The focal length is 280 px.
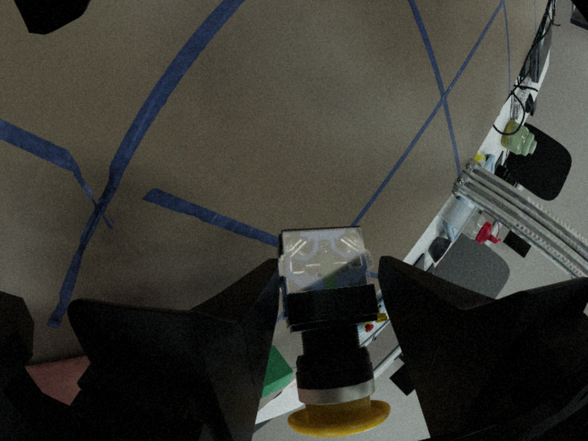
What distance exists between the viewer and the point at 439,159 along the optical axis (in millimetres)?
355

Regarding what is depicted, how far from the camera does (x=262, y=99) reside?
0.159m

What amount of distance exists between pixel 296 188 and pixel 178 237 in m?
0.099

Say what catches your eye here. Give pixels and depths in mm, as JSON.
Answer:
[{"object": "black bowl", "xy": [439, 247], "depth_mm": 816}]

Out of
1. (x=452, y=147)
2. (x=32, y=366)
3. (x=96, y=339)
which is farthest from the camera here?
(x=452, y=147)

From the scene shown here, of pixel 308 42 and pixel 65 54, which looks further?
pixel 308 42

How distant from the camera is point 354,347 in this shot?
0.090m

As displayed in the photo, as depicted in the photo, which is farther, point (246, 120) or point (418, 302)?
point (246, 120)

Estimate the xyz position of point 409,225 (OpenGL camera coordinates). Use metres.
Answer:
(0.181, -0.008, -0.410)

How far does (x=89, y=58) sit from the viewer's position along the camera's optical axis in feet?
0.293

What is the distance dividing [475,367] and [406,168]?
0.965 feet

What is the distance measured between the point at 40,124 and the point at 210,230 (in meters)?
0.134

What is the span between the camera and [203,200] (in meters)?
0.176

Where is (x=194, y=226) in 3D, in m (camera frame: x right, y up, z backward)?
(-0.068, -0.004, -0.183)

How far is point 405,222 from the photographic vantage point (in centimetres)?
39.4

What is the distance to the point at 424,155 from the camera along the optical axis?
1.050 ft

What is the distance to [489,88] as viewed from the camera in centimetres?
34.7

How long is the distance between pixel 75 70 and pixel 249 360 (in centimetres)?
14.2
